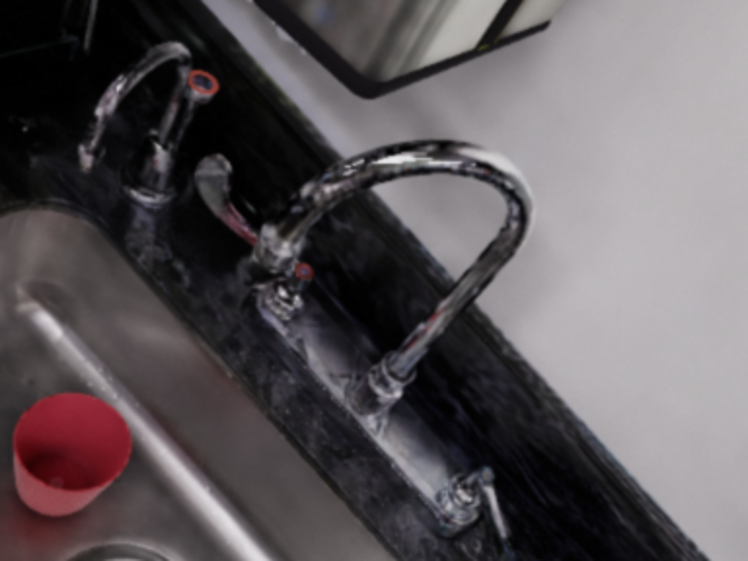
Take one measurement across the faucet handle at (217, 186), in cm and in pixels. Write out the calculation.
Real size ~ 6.0 cm
Opposite edges: (205, 157), (237, 233)
Size in pixels = sqrt((237 - 205)**2 + (233 - 157)**2) = 82 px
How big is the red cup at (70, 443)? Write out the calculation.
Real size ~ 9.1 cm
Opposite edges: (19, 495), (109, 405)
Size in pixels = sqrt((109 - 19)**2 + (495 - 405)**2) = 127 px
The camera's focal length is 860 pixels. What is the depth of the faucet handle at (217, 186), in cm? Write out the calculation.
Depth = focal length * real size / size in pixels = 860 * 6.0 / 82 = 62.9 cm
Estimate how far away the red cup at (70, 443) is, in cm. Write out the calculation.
Depth = focal length * real size / size in pixels = 860 * 9.1 / 127 = 61.6 cm
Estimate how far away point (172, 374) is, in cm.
69.3
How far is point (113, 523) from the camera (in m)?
0.69
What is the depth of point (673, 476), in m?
0.63
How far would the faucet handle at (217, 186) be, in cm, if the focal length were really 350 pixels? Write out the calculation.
Depth = focal length * real size / size in pixels = 350 * 6.0 / 82 = 25.6 cm
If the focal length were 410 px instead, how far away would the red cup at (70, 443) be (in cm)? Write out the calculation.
Depth = focal length * real size / size in pixels = 410 * 9.1 / 127 = 29.4 cm
